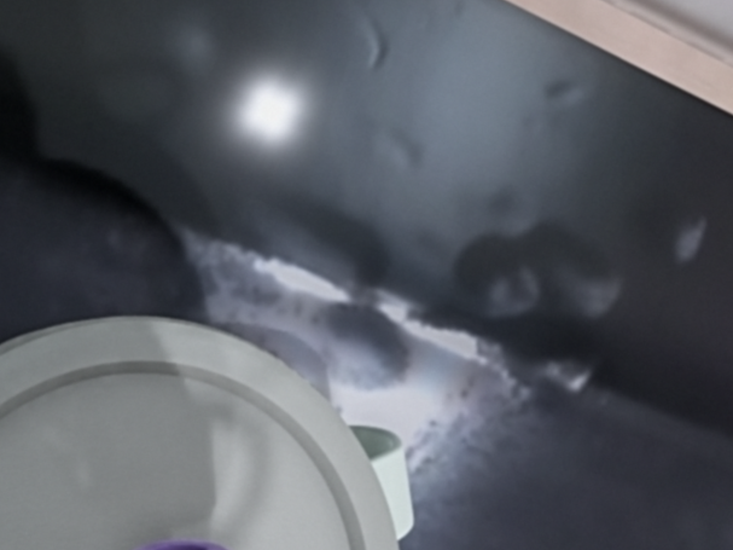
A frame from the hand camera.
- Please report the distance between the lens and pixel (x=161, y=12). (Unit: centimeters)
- 23.2 centimeters
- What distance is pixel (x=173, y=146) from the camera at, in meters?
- 0.231 meters
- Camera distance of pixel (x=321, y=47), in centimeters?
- 25.1 centimeters
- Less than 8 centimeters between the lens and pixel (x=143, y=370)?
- no
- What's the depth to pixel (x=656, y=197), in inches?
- 11.6 inches
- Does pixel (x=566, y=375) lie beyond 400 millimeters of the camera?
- no
